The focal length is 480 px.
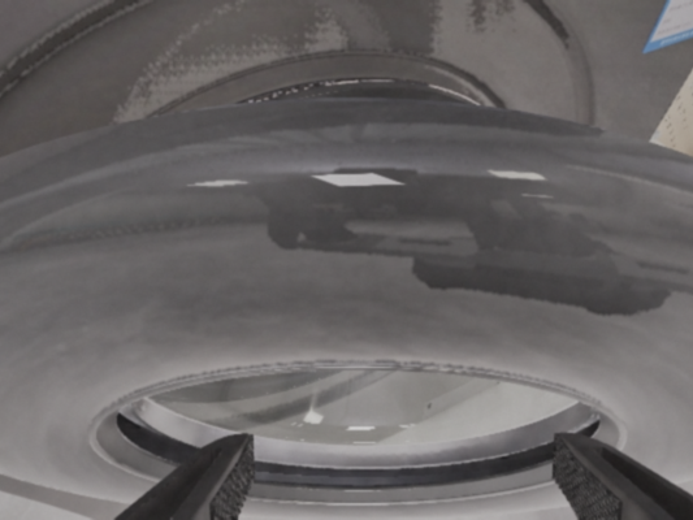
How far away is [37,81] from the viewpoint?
18.2 cm

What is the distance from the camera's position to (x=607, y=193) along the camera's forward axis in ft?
0.326

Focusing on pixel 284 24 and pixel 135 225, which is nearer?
pixel 135 225

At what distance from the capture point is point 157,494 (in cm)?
7.4

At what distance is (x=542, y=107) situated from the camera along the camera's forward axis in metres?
0.306

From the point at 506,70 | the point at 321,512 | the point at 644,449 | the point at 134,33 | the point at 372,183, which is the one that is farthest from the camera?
the point at 321,512

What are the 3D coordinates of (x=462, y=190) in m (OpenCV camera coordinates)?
(0.024, -0.014, 0.097)

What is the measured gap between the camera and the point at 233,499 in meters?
0.086

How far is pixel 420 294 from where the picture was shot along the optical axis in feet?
0.380

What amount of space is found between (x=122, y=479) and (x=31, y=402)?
0.156 meters

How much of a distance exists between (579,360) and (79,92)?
20.7 cm

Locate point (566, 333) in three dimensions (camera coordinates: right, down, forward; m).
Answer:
(0.061, 0.020, 0.129)

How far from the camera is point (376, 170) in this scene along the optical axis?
0.096m

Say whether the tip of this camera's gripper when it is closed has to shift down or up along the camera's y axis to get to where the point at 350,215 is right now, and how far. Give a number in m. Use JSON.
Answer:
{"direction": "up", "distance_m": 0.053}

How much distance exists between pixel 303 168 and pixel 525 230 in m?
0.049

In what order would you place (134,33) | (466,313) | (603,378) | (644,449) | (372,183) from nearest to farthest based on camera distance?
(372,183) < (466,313) < (603,378) < (134,33) < (644,449)

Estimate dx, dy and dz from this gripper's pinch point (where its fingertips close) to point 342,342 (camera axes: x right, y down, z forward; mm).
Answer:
(-13, -19, 39)

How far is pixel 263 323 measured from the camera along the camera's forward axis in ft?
0.421

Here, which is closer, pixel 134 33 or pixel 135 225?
pixel 135 225

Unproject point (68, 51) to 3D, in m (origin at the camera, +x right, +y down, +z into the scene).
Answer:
(-0.101, -0.076, 0.178)

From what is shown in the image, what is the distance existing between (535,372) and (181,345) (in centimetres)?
11.4

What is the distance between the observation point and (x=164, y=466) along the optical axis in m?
0.324

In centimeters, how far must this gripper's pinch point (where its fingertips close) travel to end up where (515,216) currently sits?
5.8

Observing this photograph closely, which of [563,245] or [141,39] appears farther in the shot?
[141,39]

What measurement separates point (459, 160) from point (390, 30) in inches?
5.98

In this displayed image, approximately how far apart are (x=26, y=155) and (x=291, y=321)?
0.074 meters

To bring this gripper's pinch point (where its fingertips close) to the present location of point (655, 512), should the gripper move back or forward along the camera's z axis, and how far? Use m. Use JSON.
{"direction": "back", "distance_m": 0.035}
